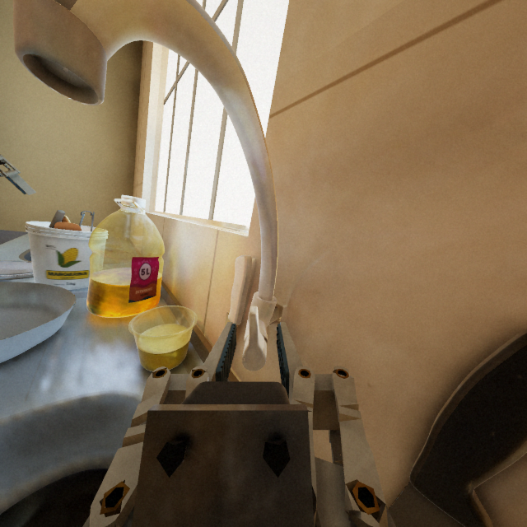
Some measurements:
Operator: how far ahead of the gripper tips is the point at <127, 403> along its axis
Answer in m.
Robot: 0.112
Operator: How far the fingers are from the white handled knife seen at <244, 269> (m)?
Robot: 0.125
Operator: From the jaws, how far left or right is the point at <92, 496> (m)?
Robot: 0.239 to the left
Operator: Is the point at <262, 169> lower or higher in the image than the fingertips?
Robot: higher
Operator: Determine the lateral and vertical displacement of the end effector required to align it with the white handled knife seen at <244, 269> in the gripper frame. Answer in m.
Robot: 0.022 to the left, then 0.032 up
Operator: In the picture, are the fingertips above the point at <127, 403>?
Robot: yes
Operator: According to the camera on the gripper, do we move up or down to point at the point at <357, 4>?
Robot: up
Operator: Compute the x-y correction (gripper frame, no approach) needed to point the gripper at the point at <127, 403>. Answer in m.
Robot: 0.216 to the left, then 0.190 down
